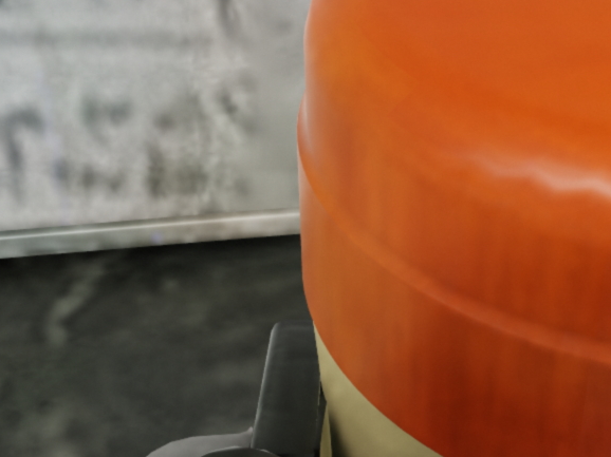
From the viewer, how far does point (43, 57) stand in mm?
376

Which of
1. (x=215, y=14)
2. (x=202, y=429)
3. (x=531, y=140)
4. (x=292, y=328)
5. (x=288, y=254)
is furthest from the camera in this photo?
(x=288, y=254)

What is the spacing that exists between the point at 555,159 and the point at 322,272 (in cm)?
3.3

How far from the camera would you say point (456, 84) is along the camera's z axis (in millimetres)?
99

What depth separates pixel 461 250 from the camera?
10.0cm

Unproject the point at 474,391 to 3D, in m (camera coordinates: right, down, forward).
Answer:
(0.014, 0.014, 0.106)

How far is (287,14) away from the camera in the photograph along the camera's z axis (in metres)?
0.372

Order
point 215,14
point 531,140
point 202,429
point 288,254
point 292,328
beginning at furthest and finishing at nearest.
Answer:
point 288,254 > point 215,14 > point 202,429 > point 292,328 > point 531,140

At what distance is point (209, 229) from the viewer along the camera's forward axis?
39.2 centimetres

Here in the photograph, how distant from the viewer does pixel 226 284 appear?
1.282ft

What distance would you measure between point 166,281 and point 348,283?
28.3 centimetres

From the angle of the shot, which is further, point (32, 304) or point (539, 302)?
point (32, 304)

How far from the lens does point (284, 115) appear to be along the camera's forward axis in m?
0.383

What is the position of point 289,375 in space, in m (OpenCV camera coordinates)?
(-0.002, 0.016, 0.143)

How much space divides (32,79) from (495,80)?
29.7 centimetres

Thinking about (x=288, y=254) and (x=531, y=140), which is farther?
(x=288, y=254)

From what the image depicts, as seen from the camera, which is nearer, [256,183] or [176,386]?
[176,386]

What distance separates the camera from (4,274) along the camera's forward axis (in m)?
0.399

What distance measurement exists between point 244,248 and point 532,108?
310mm

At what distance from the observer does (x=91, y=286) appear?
1.288 feet

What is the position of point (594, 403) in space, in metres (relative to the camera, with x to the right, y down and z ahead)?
(0.023, 0.014, 0.100)

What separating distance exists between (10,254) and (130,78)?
6.7 cm

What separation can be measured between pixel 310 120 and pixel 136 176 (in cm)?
27.5
